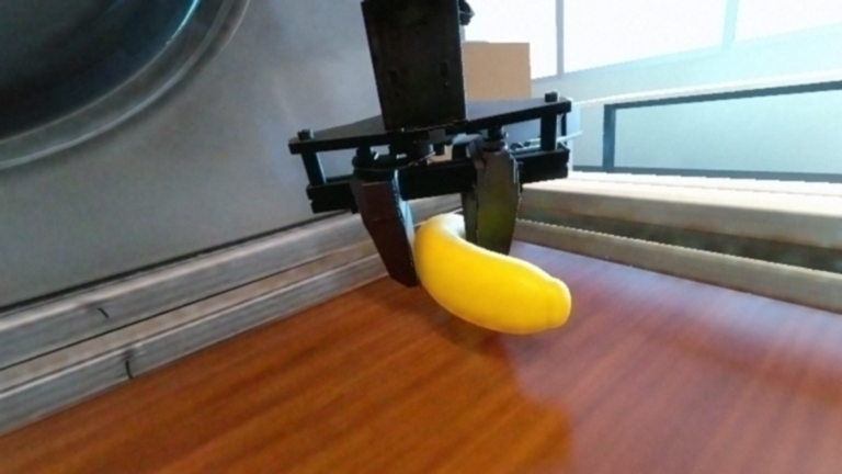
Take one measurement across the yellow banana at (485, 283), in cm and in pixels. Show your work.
True size ≈ 2.6 cm
Opposite edges: (463, 319), (504, 255)
Apparent size = √((504 − 463)² + (319 − 255)²) = 76 px
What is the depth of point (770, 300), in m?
0.143
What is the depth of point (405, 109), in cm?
11.9
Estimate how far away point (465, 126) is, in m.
0.122
